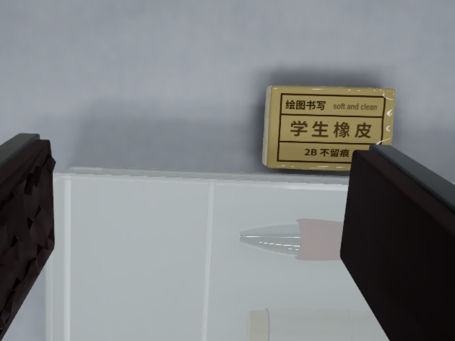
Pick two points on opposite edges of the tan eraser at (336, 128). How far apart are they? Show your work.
Real size ≈ 3.4 cm
Edges: (264, 126), (392, 130)
Size in pixels = sqrt((392 - 264)^2 + (130 - 126)^2) = 128 px
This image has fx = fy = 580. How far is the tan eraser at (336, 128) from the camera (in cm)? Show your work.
Distance from the camera = focal length * real size / size in pixels = 580 * 3.4 / 128 = 15.4 cm
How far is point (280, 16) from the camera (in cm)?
15.9
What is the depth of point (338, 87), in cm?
15.2
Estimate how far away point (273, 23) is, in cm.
15.9
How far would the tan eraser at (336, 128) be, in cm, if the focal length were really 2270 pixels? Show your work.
Distance from the camera = focal length * real size / size in pixels = 2270 * 3.4 / 128 = 60.3 cm
